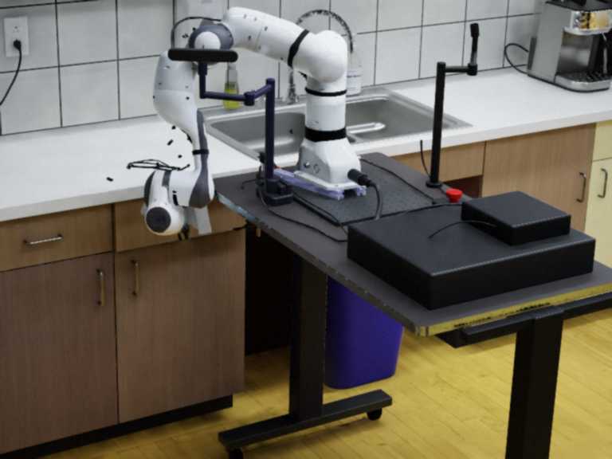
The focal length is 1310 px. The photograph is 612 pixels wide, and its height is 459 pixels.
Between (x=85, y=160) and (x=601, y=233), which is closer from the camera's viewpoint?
(x=85, y=160)

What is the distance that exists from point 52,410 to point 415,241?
1372 millimetres

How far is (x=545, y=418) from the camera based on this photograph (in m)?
3.102

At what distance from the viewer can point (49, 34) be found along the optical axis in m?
4.121

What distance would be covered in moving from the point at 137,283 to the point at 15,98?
0.763 meters

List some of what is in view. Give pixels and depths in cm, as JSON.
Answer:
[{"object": "socket", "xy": [7, 31], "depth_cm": 404.1}, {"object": "cabinet door", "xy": [156, 336], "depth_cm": 397.9}, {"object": "espresso machine", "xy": [559, 28], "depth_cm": 481.9}, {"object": "faucet spout", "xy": [316, 13], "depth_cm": 444.5}, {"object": "bottle", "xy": [231, 82], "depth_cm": 445.4}]

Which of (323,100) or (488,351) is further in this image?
(488,351)

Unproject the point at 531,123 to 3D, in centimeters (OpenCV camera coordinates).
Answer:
(76.5, -35.7, 445.2)

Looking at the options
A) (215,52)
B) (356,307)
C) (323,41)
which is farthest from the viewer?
(356,307)

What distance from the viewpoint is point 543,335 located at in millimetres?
3005

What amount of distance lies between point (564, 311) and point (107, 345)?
1478 mm

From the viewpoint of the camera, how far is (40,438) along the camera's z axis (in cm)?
388.2

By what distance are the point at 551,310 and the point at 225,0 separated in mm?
1877

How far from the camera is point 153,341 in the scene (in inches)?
156.65

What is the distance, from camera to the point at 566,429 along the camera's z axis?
423.8 cm

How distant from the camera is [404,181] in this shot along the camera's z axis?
374.7 centimetres

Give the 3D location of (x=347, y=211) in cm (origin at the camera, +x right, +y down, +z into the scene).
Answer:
(11.1, -4.8, 348.5)

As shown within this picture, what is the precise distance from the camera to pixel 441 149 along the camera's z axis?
432.6 centimetres
